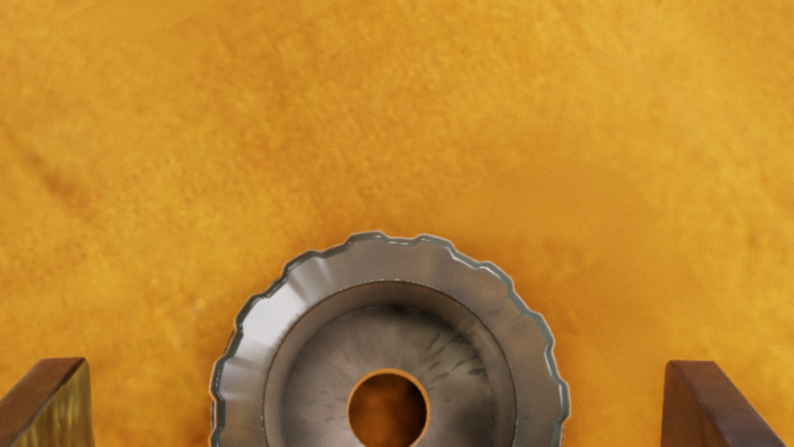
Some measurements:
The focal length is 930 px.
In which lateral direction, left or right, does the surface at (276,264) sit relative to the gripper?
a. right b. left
b
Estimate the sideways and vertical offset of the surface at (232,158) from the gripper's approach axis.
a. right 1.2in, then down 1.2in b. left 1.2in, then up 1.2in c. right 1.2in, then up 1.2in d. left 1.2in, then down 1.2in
b
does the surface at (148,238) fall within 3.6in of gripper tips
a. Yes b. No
a
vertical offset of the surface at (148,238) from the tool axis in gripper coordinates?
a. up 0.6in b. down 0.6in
a
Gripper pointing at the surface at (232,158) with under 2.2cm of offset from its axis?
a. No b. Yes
a
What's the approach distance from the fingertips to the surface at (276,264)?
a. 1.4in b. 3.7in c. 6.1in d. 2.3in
a
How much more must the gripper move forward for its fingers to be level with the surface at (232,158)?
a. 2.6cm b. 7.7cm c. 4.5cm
c
